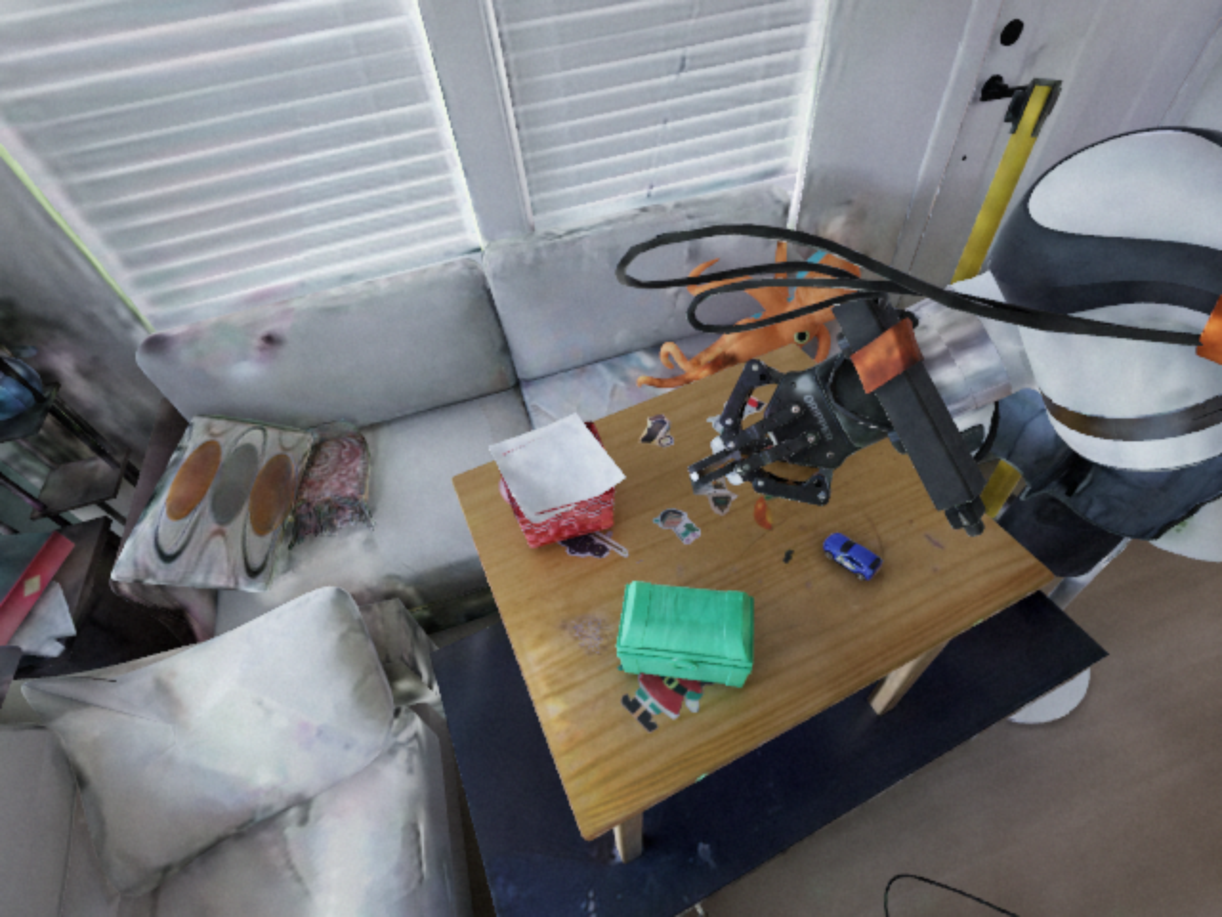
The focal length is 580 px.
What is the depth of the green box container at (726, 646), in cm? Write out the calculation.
True span ≈ 13.5 cm
Edge pixels: (620, 623), (753, 641)
Apparent span = √((753 − 620)² + (641 − 623)²) = 134 px
Depth = focal length × true span ÷ apparent span = 580 × 13.5 ÷ 134 = 58.4 cm
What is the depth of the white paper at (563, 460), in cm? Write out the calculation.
True span ≈ 12.6 cm
Edge pixels: (509, 487), (599, 443)
Apparent span = √((599 − 509)² + (487 − 443)²) = 100 px
Depth = focal length × true span ÷ apparent span = 580 × 12.6 ÷ 100 = 73.1 cm
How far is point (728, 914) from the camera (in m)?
1.241
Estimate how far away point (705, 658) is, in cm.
58.4
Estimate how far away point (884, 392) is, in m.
0.353
